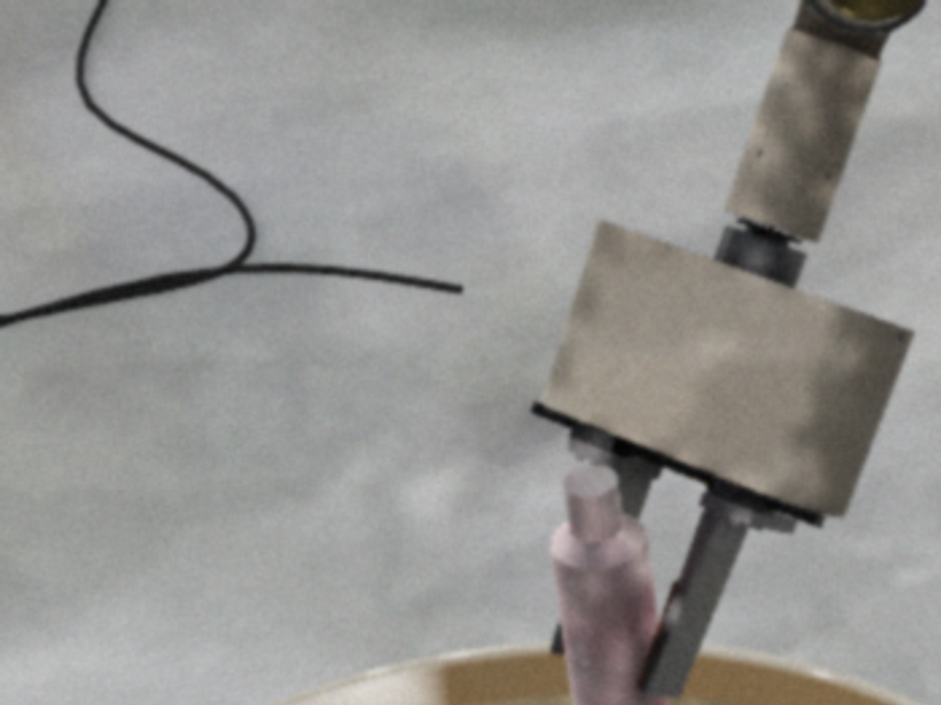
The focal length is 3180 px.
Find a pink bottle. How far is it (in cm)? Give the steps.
Pixel: (595, 647)
Edge pixels: (562, 628), (658, 614)
Apparent size = sqrt((658 - 562)^2 + (628 - 614)^2) = 97 px
Physical size ≈ 4.0 cm
Distance from the camera = focal length * physical size / apparent size = 3180 * 4.0 / 97 = 131.1 cm
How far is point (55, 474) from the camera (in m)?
2.605
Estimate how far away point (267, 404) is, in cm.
266.4
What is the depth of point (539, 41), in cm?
312.1
